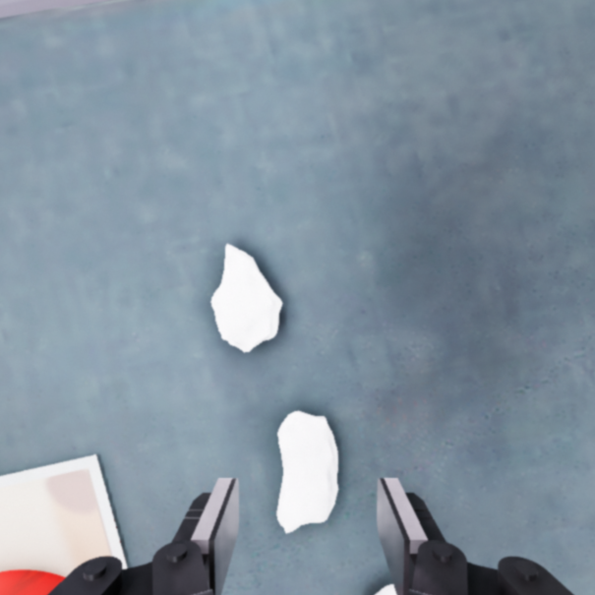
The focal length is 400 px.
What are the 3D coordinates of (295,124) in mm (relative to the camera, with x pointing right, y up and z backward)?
(-1, 77, -178)

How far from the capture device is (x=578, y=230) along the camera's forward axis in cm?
17.8

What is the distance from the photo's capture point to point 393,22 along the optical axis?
175 mm

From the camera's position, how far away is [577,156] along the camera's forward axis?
0.580 feet

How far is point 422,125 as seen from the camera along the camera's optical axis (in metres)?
0.177

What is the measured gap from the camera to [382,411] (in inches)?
7.24

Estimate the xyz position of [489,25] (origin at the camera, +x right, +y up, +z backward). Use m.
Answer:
(0.084, 0.120, -0.175)

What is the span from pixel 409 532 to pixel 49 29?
0.792ft

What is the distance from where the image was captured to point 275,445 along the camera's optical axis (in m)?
0.185

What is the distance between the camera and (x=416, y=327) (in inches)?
7.15

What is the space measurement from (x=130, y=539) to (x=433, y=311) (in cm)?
17.9

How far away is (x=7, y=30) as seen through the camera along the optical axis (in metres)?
0.178

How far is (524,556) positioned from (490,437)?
0.061 meters
